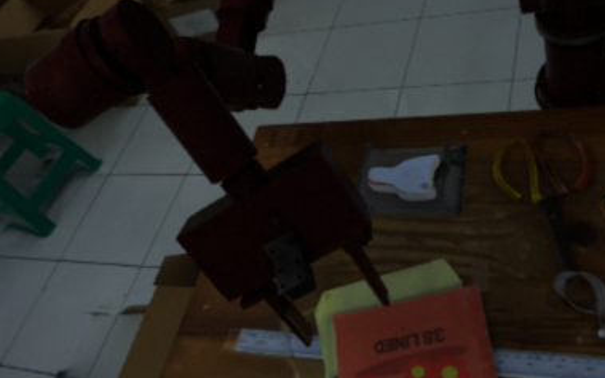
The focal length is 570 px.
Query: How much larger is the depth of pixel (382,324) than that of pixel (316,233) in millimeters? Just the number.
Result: 120
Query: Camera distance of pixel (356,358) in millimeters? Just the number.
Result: 579
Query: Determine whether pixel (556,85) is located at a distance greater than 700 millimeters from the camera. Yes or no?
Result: yes
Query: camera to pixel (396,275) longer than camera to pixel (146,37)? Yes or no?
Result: yes
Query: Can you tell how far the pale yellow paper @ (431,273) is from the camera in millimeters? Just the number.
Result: 607
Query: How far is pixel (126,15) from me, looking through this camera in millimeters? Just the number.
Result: 426
